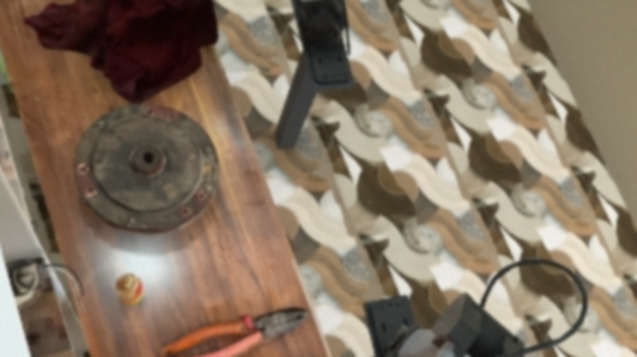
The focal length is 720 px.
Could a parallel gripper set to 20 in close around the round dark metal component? yes
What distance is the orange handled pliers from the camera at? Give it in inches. 45.5 in
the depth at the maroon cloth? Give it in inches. 48.8 in
